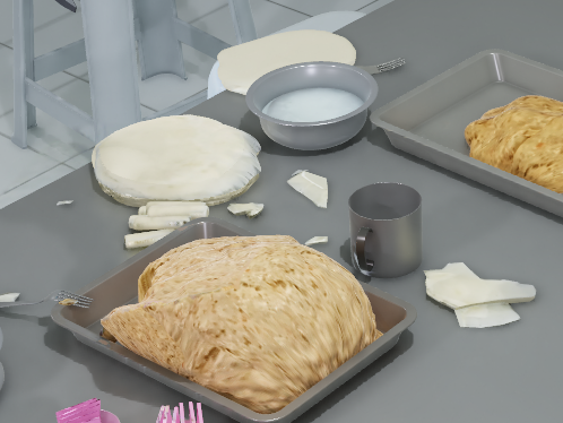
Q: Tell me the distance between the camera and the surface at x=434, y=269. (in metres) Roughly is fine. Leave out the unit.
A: 2.5
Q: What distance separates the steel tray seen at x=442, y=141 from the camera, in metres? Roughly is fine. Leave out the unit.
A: 2.8
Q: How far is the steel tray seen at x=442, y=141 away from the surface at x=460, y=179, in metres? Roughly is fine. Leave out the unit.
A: 0.1
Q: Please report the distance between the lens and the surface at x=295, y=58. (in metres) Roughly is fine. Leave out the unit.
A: 3.0
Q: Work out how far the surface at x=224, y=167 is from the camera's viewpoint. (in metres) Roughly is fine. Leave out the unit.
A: 2.7
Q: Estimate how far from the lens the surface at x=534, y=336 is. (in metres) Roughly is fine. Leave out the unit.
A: 2.4
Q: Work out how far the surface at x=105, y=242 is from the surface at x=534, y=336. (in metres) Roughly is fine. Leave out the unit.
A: 0.6
